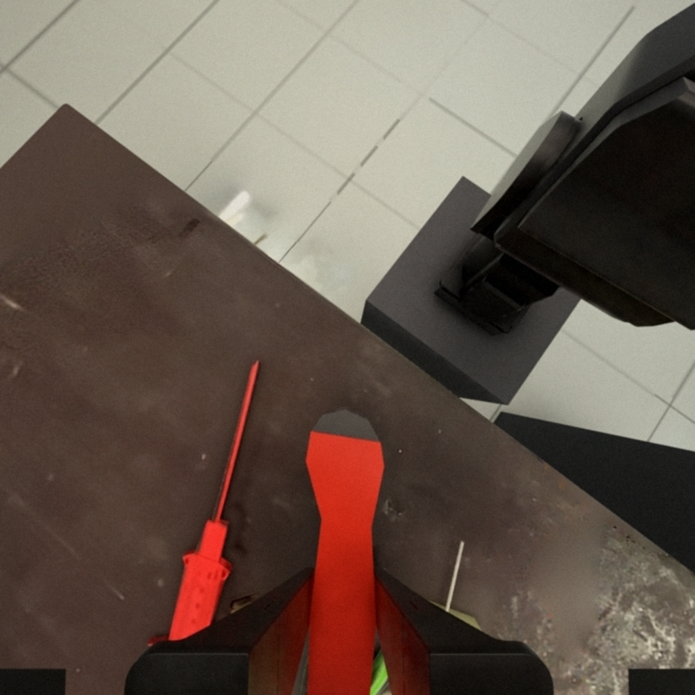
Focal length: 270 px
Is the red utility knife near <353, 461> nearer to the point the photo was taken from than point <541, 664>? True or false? False
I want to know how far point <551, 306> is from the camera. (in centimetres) 22.2 cm
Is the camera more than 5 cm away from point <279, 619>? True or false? True
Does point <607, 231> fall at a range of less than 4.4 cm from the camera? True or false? False
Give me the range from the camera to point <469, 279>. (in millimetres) 192 mm
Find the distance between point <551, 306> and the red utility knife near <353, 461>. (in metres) 0.210 m
